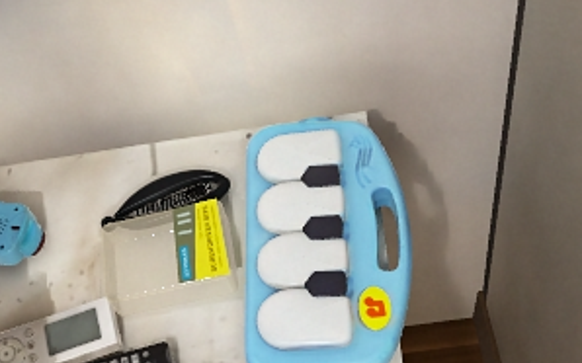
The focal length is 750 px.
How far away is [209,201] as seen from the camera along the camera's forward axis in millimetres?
702

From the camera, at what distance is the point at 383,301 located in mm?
627

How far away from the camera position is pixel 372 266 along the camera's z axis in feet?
2.132

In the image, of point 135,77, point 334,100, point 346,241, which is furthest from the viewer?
point 334,100

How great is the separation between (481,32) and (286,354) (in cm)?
39.5

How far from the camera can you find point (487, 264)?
1.214m

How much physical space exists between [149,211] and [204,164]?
7.8 cm

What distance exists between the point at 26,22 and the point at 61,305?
0.277 meters

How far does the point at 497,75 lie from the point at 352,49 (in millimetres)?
169

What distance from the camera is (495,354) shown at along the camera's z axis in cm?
124.0

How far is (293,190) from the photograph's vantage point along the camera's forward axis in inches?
27.28

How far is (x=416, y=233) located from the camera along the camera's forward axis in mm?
1127

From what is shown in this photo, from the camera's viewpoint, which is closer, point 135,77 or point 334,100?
point 135,77

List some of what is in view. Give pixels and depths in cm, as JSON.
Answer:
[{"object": "blue toy piano", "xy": [323, 272], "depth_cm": 64.1}, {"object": "clear plastic case", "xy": [133, 262], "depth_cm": 67.6}, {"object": "blue toy phone", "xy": [12, 229], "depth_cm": 72.8}]

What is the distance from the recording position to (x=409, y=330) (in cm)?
139.9

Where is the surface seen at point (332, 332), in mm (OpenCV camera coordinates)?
(34, 124, 609)

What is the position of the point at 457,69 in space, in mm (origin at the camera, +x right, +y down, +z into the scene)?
(177, -118, 839)
